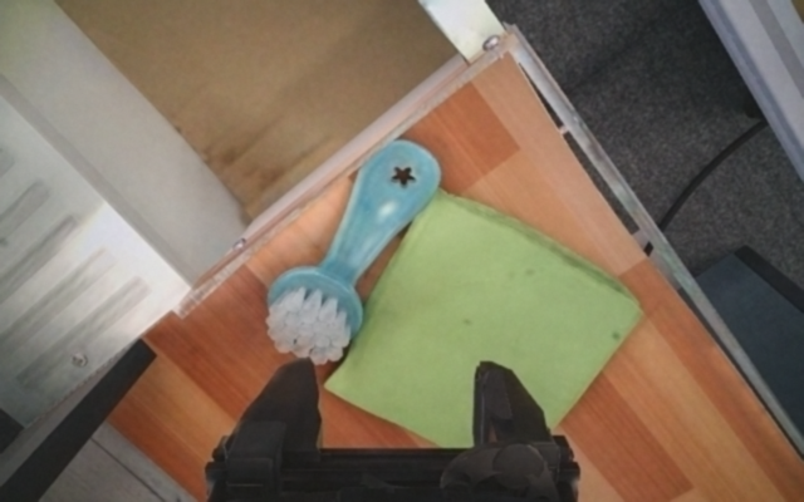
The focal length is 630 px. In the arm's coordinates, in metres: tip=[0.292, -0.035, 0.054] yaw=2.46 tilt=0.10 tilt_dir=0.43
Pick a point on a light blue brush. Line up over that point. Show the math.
Light blue brush: pixel (323, 321)
Spot straight below the gripper: (404, 314)
Gap right in the picture ≈ -0.031 m
Gap up in the picture ≈ 0.007 m
Picture right, in the arm's axes = (cos(yaw), sin(yaw)) = (cos(2.46), sin(2.46)) = (-0.777, 0.630)
Picture up, in the arm's axes = (-sin(yaw), cos(yaw)) = (-0.630, -0.777)
Move = gap right × picture right + gap up × picture up = -0.031 × (-0.777, 0.630) + 0.007 × (-0.630, -0.777) = (0.020, -0.025) m
Target = tip + move = (0.292, -0.035) + (0.020, -0.025) = (0.312, -0.060) m
Distance to move = √(0.020² + (-0.025)²) = 0.032 m
Lined up before moving (within 0.02 m)? 0.032 ≥ 0.02, so no
